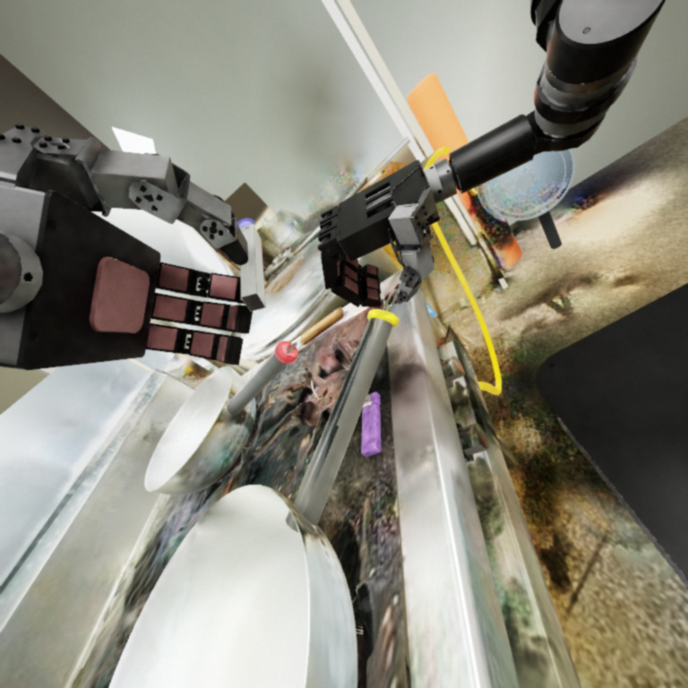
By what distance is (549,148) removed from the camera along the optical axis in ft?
1.121

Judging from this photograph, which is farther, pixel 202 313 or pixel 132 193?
pixel 202 313

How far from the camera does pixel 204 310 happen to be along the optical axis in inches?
12.60

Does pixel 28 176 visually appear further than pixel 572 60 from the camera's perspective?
No

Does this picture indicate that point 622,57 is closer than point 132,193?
No

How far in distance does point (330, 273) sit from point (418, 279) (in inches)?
5.38

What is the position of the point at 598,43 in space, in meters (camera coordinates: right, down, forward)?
(0.194, -0.229, 0.225)

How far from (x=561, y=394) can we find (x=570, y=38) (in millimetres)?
550

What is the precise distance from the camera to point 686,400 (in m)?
0.460

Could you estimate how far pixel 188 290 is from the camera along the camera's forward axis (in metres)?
0.326

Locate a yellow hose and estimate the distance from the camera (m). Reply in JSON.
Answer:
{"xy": [493, 389], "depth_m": 0.677}

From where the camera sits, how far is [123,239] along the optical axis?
238mm

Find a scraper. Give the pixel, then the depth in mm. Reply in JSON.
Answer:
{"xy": [331, 317], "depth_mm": 591}

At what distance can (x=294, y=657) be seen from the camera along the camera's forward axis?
25.4 cm

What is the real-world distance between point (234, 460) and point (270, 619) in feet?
0.830

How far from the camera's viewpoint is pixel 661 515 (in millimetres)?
408

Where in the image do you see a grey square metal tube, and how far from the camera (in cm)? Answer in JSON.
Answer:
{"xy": [246, 226], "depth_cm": 30.6}

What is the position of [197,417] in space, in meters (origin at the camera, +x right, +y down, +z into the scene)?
(-0.328, 0.164, 0.662)

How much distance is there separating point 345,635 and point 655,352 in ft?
2.179

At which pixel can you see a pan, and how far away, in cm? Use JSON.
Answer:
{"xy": [211, 411], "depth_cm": 67.1}

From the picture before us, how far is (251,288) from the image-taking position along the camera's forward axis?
260 millimetres

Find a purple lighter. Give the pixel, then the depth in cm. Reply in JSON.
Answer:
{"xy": [374, 399], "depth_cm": 37.0}
